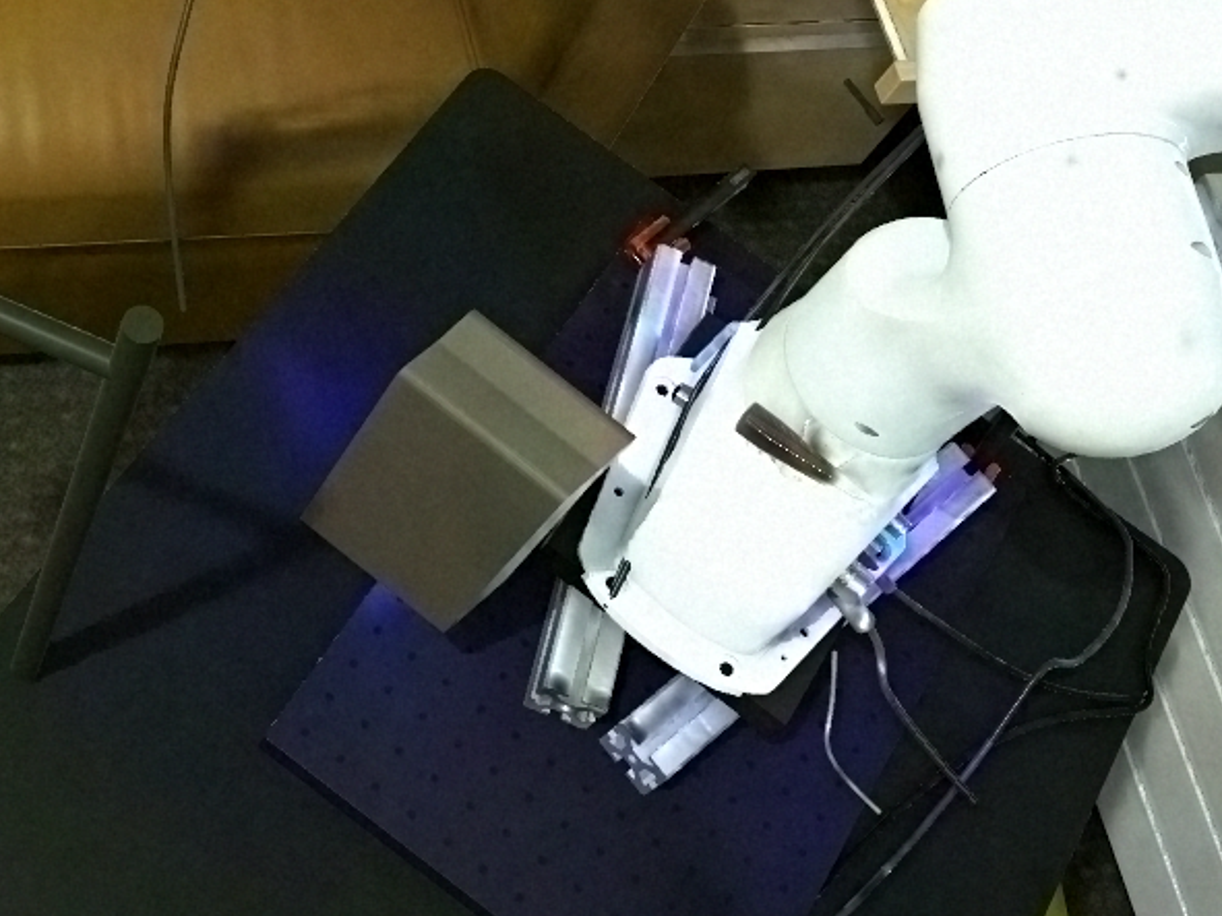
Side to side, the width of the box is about 0.11 meters.
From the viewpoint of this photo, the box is 0.99 meters away.
